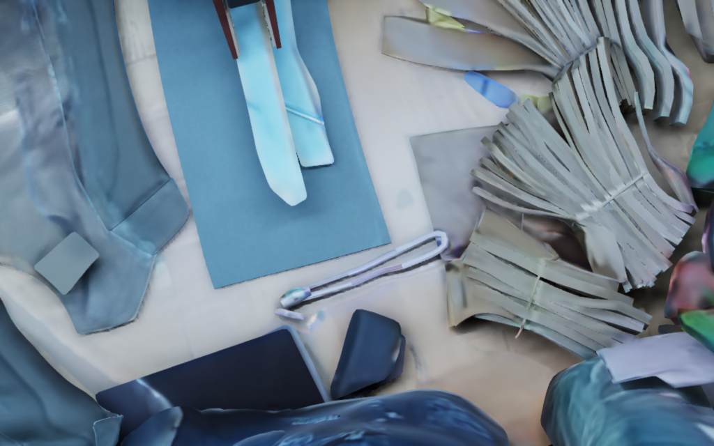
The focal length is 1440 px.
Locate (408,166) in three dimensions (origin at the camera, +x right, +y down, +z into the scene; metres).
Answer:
(0.039, -0.043, 1.099)

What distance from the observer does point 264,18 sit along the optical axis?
3.520 ft

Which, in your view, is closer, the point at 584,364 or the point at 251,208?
the point at 584,364

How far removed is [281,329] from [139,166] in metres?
0.166

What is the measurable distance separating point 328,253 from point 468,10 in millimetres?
214

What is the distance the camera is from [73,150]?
3.598 feet

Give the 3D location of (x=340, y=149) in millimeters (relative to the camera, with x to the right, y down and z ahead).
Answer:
(-13, -56, 1098)

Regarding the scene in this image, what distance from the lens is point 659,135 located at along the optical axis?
110.0 cm

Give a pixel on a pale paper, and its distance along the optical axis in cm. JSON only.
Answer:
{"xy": [670, 364], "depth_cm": 97.0}

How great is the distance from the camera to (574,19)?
1.073 m

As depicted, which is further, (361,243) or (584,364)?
(361,243)

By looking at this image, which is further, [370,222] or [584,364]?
[370,222]

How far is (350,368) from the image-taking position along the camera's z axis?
1061 millimetres

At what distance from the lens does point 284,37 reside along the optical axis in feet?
3.643

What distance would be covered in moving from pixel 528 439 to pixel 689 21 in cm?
33.3

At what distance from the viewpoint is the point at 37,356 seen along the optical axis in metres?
1.061

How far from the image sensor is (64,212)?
3.583 feet

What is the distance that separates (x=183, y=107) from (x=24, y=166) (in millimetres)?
129
